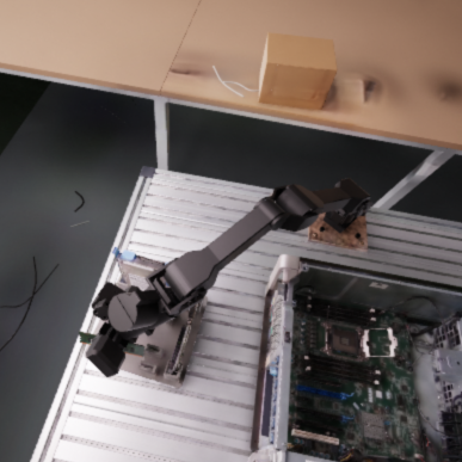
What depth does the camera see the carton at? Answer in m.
1.25
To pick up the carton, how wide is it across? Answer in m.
0.26
